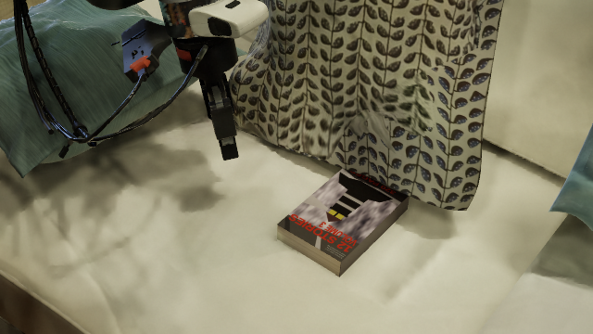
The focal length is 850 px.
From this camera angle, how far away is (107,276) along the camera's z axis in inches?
42.16

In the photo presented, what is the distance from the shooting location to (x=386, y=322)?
1.04 meters

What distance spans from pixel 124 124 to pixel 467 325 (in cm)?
54.7

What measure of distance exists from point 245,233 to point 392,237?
198mm

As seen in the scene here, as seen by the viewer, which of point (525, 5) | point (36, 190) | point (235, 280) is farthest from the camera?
point (525, 5)

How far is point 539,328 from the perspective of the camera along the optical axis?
1.06 m

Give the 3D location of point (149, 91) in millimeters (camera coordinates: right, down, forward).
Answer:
(-204, -105, 1189)

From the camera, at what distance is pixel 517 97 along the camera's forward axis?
4.238ft

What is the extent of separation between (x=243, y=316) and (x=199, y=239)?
138mm

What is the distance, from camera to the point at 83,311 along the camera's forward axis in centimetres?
104.9

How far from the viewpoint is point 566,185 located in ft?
3.51

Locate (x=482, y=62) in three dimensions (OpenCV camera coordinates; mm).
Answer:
(232, -130, 1067)

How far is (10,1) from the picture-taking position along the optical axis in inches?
57.98

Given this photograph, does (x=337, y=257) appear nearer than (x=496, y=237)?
Yes

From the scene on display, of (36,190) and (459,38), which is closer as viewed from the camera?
(459,38)

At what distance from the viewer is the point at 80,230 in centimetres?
112.0

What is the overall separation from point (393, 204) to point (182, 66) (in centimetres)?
34.0
